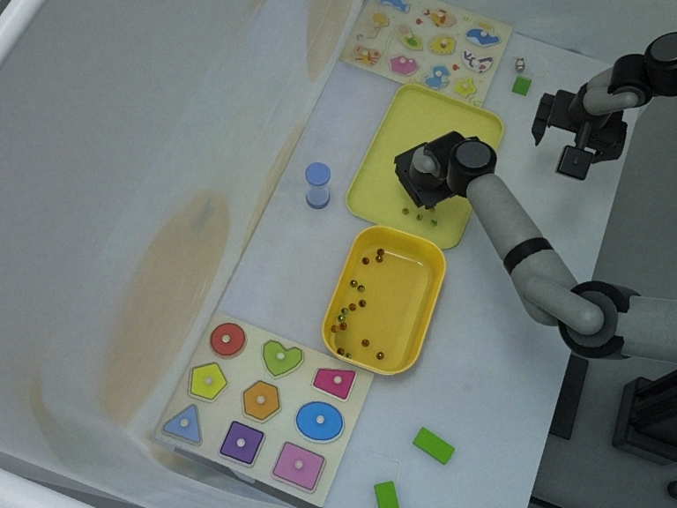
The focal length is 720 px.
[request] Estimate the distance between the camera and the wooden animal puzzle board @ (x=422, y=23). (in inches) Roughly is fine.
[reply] approximately 55 inches
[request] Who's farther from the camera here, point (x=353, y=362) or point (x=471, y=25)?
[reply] point (x=471, y=25)
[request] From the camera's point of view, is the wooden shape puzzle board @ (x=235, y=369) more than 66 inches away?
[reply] no
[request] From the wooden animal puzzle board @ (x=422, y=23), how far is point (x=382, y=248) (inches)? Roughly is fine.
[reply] approximately 19 inches
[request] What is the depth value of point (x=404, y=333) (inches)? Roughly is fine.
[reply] approximately 46 inches
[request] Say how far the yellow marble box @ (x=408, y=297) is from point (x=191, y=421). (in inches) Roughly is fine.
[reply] approximately 16 inches
